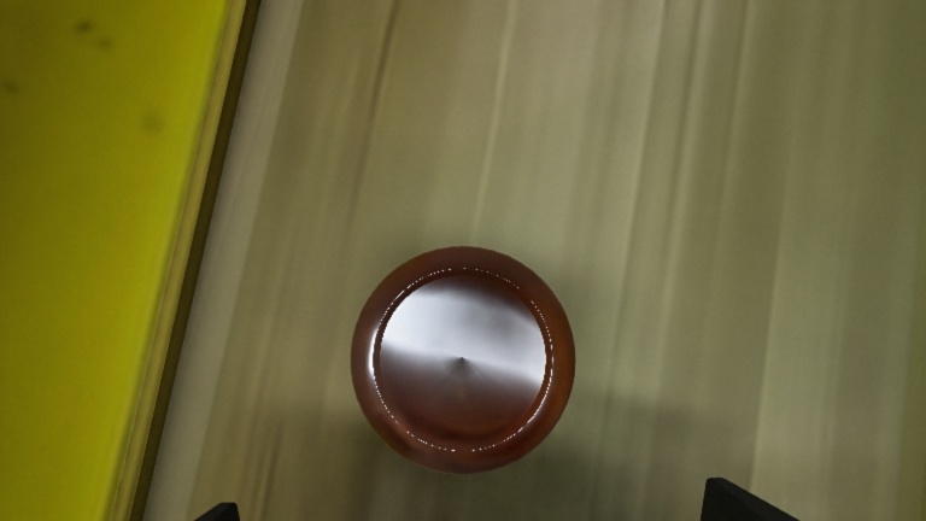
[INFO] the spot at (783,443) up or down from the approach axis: down
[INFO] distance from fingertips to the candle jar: 5 centimetres
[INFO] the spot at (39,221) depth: 20 centimetres
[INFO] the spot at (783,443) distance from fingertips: 16 centimetres
